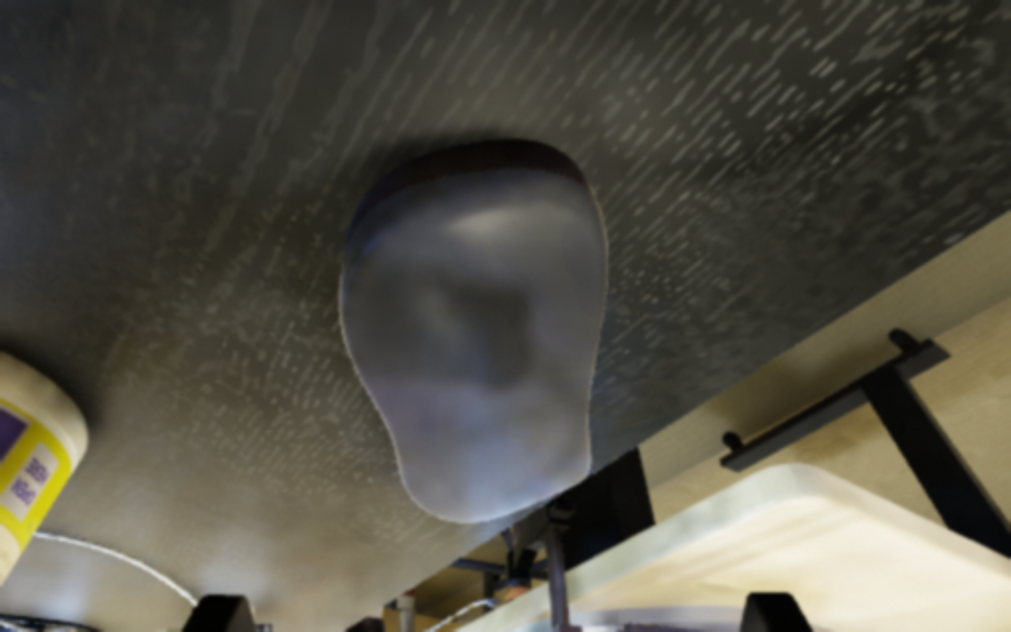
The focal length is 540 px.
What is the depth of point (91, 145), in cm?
15.2
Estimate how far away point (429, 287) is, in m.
0.133
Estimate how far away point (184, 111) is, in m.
0.145
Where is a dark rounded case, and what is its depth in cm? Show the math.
Position in the image: (494, 372)
Endpoints: (342, 330), (599, 330)
Size in pixels = 599 - 342 = 257 px
Physical size ≈ 7.3 cm
Distance from the camera = focal length * physical size / size in pixels = 540 * 7.3 / 257 = 15.3 cm
